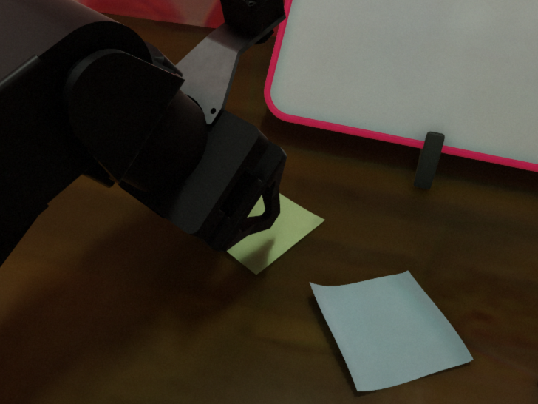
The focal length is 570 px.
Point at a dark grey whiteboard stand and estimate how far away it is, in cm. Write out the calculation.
Pixel: (421, 180)
Opposite edges: (421, 187), (435, 132)
Apparent span = √((435 − 421)² + (187 − 132)²) = 57 px
Actual span ≈ 4.3 cm
Distance from the camera = focal length × actual span ÷ apparent span = 570 × 4.3 ÷ 57 = 43.0 cm
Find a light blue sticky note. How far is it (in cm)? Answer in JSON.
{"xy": [366, 317], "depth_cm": 35.4}
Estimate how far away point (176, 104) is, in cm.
27.6
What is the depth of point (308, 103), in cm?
46.4
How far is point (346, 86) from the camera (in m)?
0.458
